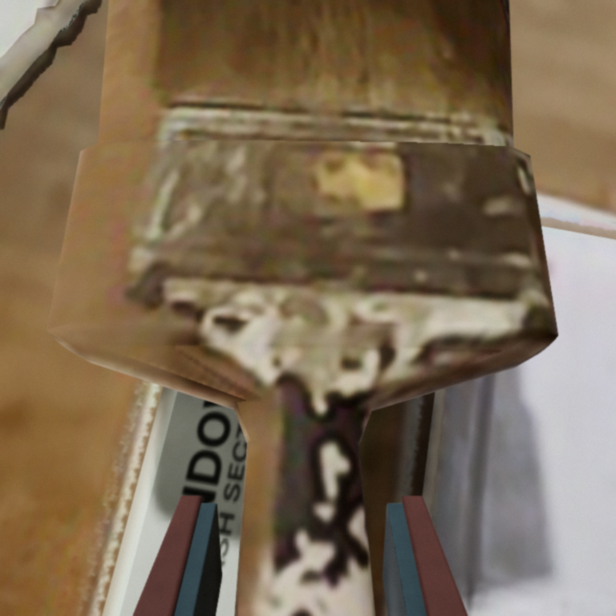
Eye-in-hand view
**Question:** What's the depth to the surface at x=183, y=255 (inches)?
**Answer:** 5.4 inches

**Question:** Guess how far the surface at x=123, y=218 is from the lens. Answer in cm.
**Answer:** 14.1 centimetres

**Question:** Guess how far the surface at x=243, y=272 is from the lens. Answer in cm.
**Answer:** 13.4 centimetres

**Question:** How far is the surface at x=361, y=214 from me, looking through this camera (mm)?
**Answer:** 140 millimetres

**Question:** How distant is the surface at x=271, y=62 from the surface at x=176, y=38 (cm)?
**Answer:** 2.8 centimetres

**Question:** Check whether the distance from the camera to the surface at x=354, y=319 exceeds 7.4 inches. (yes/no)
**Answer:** no

